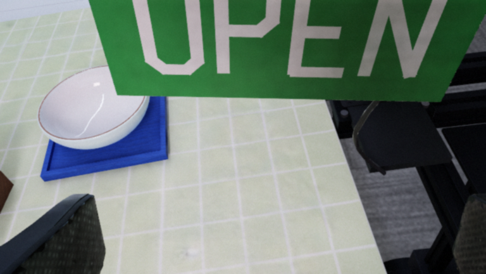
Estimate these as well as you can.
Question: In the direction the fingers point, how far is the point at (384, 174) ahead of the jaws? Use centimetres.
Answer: 25.7

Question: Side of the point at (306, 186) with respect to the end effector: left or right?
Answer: right

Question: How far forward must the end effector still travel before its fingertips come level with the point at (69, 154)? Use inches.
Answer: 12.2

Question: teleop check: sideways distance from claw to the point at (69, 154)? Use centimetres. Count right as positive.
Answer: -21.2

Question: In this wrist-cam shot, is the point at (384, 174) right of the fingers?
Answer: Yes.

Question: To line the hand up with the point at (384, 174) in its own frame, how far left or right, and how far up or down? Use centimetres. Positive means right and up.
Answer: [13.5, -14.8]

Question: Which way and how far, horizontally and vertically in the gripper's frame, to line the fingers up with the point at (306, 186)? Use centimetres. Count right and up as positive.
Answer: [5.4, -15.6]

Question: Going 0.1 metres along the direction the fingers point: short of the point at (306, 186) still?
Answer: Yes.

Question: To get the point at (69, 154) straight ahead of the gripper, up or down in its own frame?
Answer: down

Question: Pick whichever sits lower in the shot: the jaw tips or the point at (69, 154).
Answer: The jaw tips.

